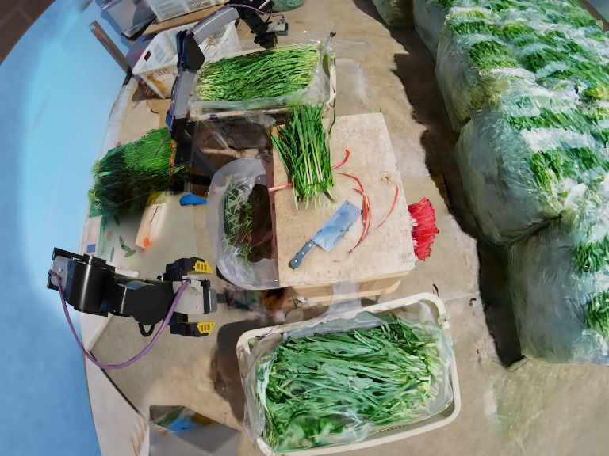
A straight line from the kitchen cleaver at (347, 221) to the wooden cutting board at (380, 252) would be 14.0 cm long.
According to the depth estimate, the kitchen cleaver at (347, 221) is 83.7 cm from the camera.
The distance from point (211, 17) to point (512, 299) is 165.9 cm.
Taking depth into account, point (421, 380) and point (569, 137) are 115.5 cm apart.
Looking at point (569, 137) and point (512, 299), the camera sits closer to point (569, 137).
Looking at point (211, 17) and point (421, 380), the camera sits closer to point (421, 380).
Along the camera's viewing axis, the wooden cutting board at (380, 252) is 79.7 cm out.
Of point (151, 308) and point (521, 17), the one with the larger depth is point (521, 17).
